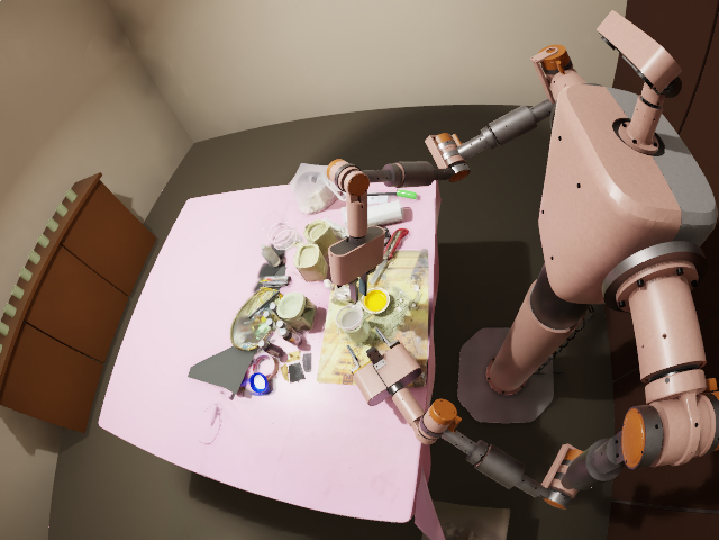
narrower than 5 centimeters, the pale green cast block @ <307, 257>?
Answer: no
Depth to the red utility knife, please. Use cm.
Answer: roughly 104.3 centimeters
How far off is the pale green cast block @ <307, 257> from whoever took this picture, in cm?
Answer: roughly 101.5 centimeters
